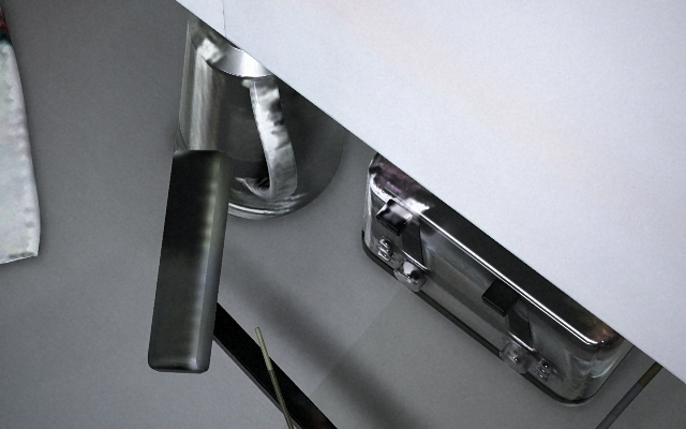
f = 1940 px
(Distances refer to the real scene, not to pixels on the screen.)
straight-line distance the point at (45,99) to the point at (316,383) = 0.39m
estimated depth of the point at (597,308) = 1.30m
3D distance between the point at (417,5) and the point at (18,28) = 0.89m
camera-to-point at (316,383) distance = 1.80m
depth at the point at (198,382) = 1.80m
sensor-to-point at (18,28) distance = 1.93m
